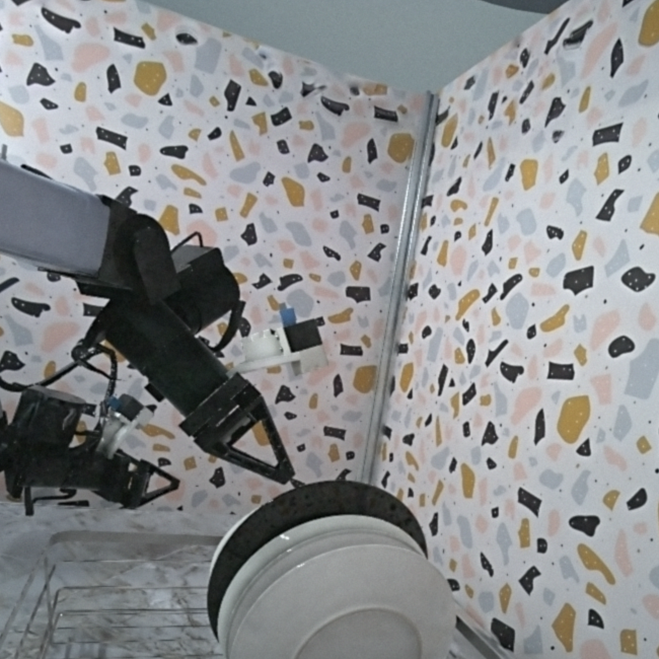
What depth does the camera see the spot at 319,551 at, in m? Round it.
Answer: around 0.46 m
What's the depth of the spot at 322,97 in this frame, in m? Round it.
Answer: around 1.23 m
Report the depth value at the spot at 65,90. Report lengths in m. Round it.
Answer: around 1.11 m
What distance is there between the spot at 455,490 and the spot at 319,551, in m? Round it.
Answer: around 0.53 m
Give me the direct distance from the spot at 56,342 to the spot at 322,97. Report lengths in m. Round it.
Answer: around 0.71 m
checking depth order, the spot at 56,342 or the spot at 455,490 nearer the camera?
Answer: the spot at 455,490
